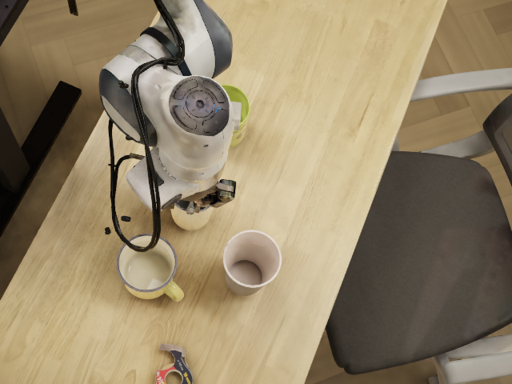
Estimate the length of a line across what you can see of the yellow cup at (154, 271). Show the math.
True size ≈ 9.0 cm
Endpoints: (120, 278), (176, 267)
Size in pixels = sqrt((176 - 120)^2 + (278 - 267)^2) = 57 px
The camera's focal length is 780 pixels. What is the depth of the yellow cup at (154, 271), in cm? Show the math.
Distance = focal length * true size / size in pixels = 780 * 9.0 / 57 = 123.2 cm
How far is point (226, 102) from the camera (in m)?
0.878
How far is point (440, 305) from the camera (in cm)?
158.6
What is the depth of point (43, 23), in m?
2.212
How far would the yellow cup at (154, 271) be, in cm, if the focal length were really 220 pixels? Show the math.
Distance = focal length * true size / size in pixels = 220 * 9.0 / 57 = 34.7 cm
